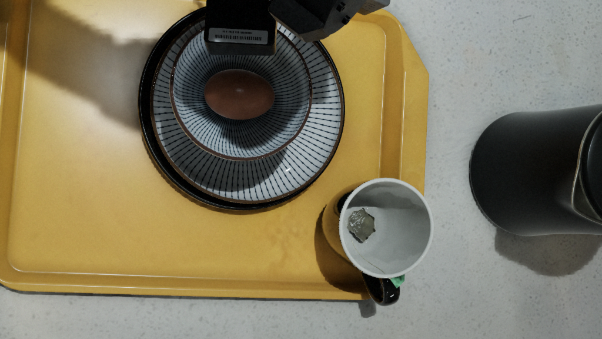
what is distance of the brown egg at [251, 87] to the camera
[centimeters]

55.9

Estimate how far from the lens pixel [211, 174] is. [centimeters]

63.4

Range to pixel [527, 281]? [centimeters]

75.0

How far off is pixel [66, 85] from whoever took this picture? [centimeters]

62.8

